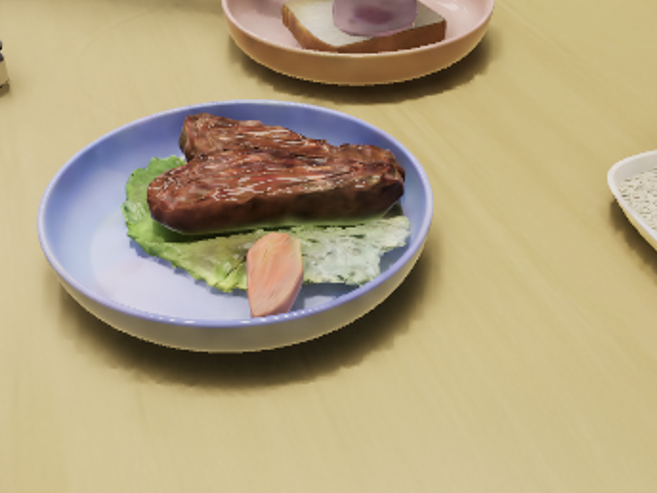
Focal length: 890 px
farther from camera (the meat located at 266,190 vs the surface at 428,81):
The surface at 428,81
distance camera to the surface at 593,94:
64cm
d(the meat located at 266,190, the surface at 444,193):
12cm
farther one between the surface at 21,480 and the surface at 444,193:
The surface at 444,193
